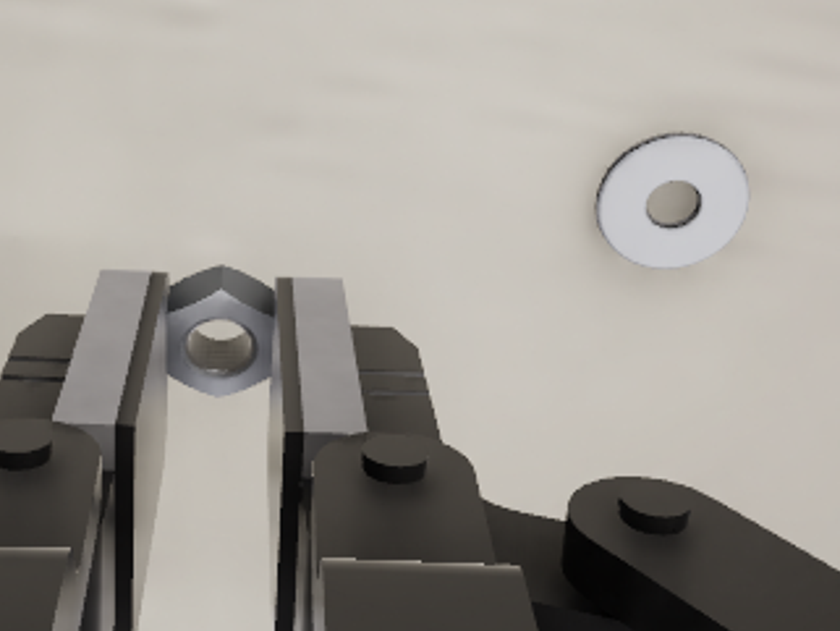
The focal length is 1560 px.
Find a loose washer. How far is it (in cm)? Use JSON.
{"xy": [713, 216], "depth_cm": 20.8}
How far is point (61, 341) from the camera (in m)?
0.147
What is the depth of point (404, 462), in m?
0.113
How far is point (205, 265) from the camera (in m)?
0.215
